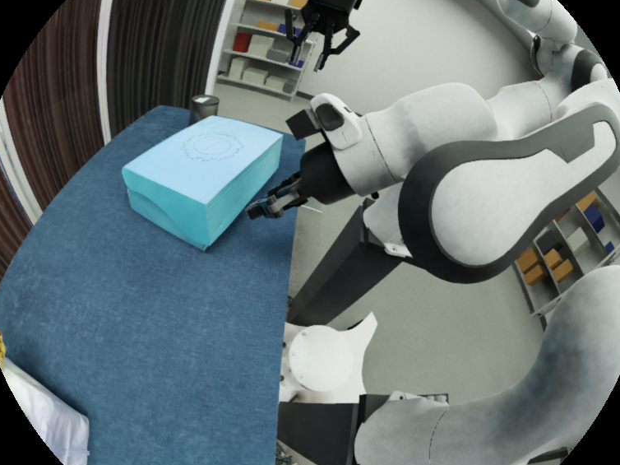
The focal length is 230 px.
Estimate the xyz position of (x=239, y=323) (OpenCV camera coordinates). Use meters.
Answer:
(-0.110, 0.143, 0.335)

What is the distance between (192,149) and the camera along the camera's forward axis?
0.384 metres

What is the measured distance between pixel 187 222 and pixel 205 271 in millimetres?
89

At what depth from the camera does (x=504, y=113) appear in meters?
0.266

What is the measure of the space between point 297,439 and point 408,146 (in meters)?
0.650

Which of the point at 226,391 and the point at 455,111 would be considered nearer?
the point at 455,111

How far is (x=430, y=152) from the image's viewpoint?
0.452ft

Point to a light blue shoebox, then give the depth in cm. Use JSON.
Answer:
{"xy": [219, 161], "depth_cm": 37.7}

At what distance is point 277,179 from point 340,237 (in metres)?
0.269

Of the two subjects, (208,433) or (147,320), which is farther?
(147,320)

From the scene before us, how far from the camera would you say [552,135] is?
88 mm

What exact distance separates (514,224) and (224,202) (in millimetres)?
362

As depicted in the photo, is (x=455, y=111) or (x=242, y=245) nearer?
(x=455, y=111)

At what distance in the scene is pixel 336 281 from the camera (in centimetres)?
69.6

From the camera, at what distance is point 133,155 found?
1.528 feet

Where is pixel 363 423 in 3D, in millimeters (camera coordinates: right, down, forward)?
(81, 294, 270)

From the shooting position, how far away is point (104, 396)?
0.579 ft

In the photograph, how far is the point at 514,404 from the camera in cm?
10.1
